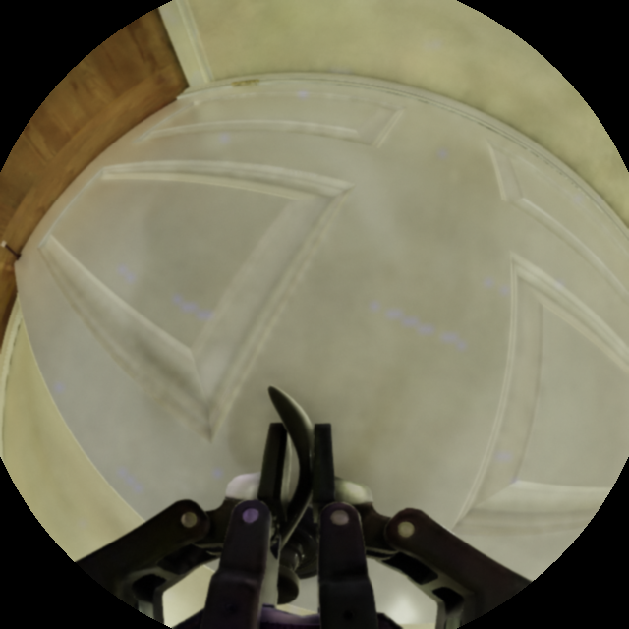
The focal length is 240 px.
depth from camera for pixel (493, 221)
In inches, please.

7.6 inches

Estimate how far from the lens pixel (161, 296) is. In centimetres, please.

17.1 centimetres

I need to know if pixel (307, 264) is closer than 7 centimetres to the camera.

No

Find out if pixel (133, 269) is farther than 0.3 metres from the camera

No

